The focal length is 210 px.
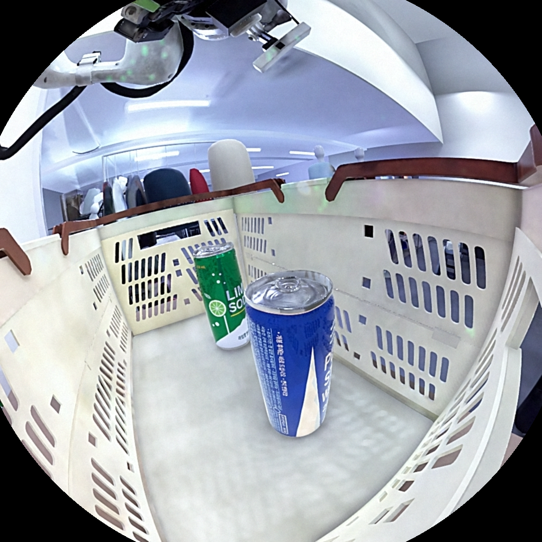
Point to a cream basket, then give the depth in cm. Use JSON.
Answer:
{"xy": [183, 387], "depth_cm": 19.8}

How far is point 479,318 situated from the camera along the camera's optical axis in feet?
0.26

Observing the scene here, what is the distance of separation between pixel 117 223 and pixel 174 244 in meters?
0.10

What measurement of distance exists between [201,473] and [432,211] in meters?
0.25

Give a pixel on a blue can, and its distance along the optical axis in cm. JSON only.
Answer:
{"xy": [297, 387], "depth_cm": 10.8}

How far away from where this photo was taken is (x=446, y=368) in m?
0.96

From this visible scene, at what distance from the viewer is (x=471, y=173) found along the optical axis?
6.5 cm

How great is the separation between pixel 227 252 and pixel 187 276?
0.14 meters

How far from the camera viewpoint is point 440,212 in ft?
0.30

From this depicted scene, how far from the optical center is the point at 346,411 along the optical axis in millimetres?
153

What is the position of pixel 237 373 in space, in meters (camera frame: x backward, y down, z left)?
(-0.219, 0.118, 0.038)

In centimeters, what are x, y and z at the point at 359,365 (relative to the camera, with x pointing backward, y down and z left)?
(-18.9, 9.8, -9.2)

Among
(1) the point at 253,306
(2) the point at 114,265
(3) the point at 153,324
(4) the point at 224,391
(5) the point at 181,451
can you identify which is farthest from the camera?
(3) the point at 153,324

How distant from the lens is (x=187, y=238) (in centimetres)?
31.2

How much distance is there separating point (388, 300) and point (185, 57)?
1.414ft

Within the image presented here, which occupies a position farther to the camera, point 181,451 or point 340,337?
point 340,337

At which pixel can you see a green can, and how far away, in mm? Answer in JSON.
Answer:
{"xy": [225, 287], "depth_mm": 226}

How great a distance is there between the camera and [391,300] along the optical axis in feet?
0.47

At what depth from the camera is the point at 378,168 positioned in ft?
0.38

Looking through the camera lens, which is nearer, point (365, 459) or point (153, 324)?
point (365, 459)
